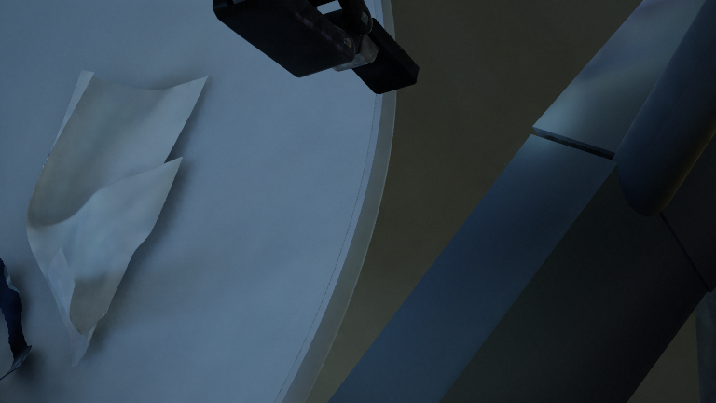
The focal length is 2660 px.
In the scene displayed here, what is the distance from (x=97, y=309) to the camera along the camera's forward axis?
48.35 inches

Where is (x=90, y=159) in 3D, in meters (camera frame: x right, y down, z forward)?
(-0.130, -0.021, 1.288)

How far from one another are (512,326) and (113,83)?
2.945ft

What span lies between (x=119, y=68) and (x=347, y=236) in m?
0.235

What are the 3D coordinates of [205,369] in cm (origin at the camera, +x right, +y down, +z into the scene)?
(-6.7, 7.4, 116.0)

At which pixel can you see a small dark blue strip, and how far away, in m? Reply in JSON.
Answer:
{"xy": [11, 311], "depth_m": 1.263}

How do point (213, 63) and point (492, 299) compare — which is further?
point (213, 63)

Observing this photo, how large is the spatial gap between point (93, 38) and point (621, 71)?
952 mm

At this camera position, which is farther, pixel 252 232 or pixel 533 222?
pixel 252 232

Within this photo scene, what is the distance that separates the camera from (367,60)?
1072mm

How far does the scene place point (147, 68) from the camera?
1337 mm

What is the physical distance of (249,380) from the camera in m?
1.140

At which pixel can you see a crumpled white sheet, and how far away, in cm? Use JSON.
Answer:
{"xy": [75, 229], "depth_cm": 125.6}

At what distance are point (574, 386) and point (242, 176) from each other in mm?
800

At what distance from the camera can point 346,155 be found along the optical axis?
1.201m

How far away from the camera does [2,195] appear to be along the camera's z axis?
4.388ft

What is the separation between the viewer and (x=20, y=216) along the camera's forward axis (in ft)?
4.318

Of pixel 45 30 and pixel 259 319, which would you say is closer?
pixel 259 319

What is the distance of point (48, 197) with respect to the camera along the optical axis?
4.173 ft
